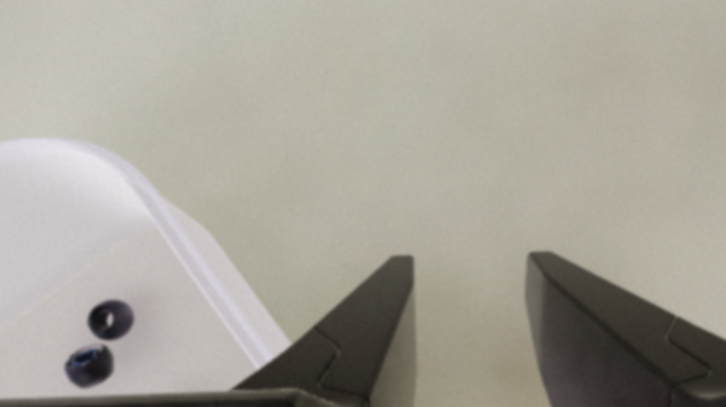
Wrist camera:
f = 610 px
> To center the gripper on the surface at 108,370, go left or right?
Left.
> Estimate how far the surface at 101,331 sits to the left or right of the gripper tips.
10.2 centimetres left.
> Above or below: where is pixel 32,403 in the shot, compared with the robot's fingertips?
Below.
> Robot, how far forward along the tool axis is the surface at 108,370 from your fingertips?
5.2 centimetres.
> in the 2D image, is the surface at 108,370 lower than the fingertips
Yes.
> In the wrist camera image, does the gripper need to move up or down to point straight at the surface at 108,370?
Down.
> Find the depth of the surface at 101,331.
18.1 centimetres.
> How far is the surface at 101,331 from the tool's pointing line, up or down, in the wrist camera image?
4.7 centimetres down.
